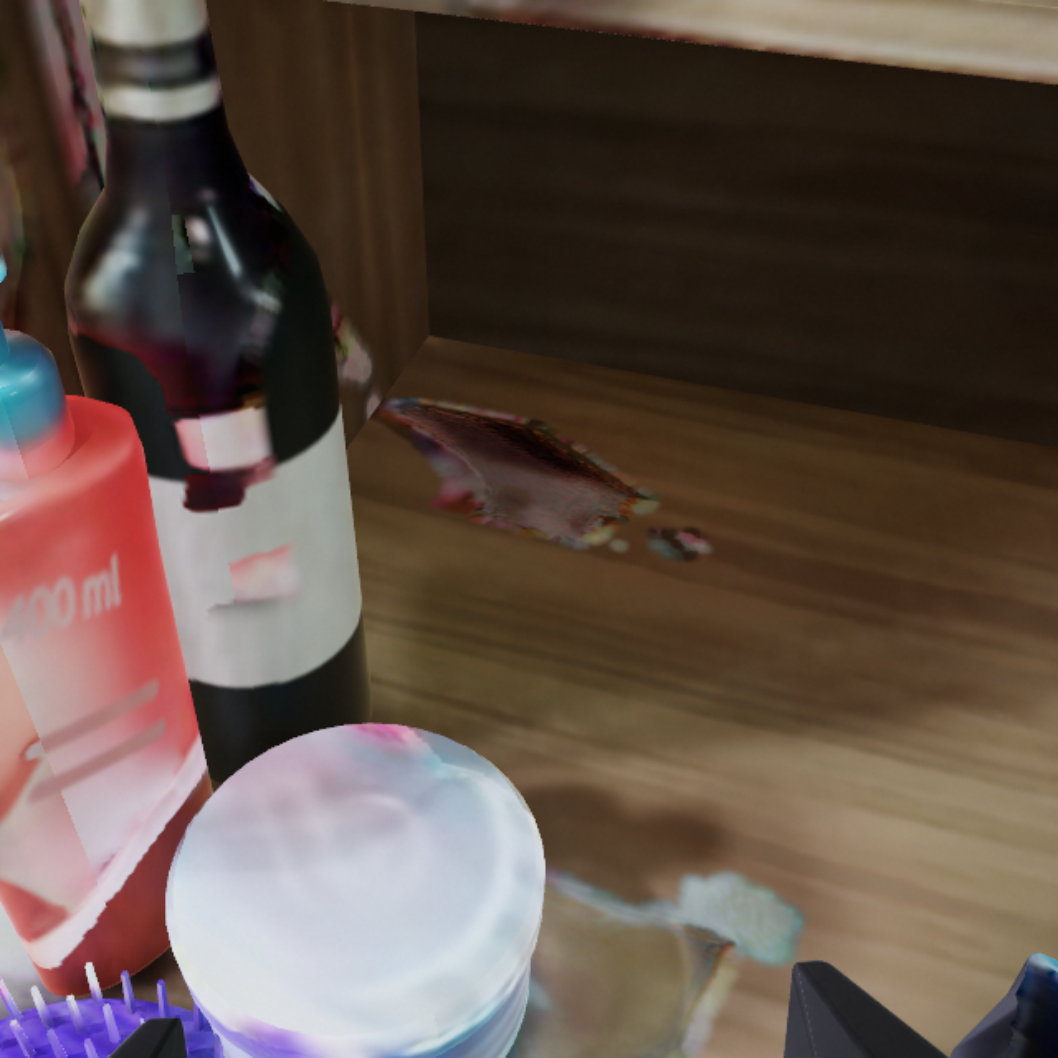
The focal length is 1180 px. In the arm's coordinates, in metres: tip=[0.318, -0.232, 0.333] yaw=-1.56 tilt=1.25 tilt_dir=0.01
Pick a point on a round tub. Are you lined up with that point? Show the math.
Round tub: pixel (266, 908)
Where the gripper would land if lowered straight down: below the picture
Error right in the picture ≈ -0.054 m
Error up in the picture ≈ 0.117 m
Picture right, in the arm's axes = (cos(yaw), sin(yaw)) = (cos(-1.56), sin(-1.56)) = (0.011, -1.000)
Picture up, in the arm's axes = (-sin(yaw), cos(yaw)) = (1.000, 0.011)
Move = error right × picture right + error up × picture up = -0.054 × (0.011, -1.000) + 0.117 × (1.000, 0.011) = (0.116, 0.055) m
New position = tip + move = (0.318, -0.232) + (0.116, 0.055) = (0.434, -0.177) m
Length of the move = √(0.116² + 0.055²) = 0.128 m
Lined up (within 0.02 m)? 0.128 ≥ 0.02, so no
